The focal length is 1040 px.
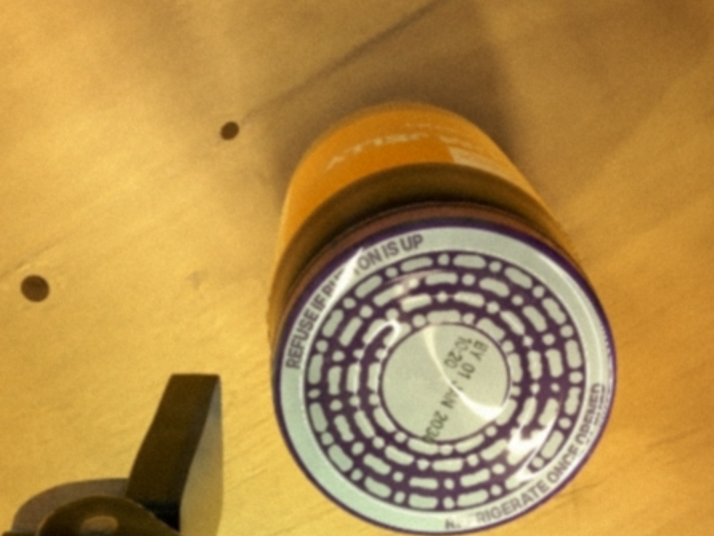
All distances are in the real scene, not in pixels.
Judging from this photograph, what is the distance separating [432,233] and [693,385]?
0.619 ft

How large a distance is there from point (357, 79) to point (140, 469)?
0.204 meters

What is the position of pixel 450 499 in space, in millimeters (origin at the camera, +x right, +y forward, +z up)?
(18, 203, -45)

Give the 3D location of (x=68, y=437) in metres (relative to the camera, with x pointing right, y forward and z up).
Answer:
(-0.094, 0.340, -0.055)

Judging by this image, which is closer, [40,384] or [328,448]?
[328,448]

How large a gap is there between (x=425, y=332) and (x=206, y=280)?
145mm

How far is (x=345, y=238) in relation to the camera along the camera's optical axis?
194 mm

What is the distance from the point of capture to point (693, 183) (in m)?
0.321

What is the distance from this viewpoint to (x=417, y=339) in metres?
0.194

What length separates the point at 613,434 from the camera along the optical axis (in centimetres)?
34.5

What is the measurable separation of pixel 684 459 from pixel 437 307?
0.193 metres

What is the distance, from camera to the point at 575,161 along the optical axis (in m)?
0.318

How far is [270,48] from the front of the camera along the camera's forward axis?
30.5cm

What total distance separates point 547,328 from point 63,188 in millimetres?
178

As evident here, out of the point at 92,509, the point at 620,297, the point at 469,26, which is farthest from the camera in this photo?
the point at 620,297

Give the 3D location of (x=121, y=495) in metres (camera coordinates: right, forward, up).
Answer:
(-0.028, 0.122, -0.026)

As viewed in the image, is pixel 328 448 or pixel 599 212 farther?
pixel 599 212

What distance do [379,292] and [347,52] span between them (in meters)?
0.134

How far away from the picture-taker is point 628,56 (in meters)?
0.309

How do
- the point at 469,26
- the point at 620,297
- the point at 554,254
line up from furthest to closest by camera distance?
the point at 620,297
the point at 469,26
the point at 554,254

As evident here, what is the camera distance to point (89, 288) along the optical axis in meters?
0.325

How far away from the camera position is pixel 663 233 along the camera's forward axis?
12.80 inches

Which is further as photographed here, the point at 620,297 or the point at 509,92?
the point at 620,297
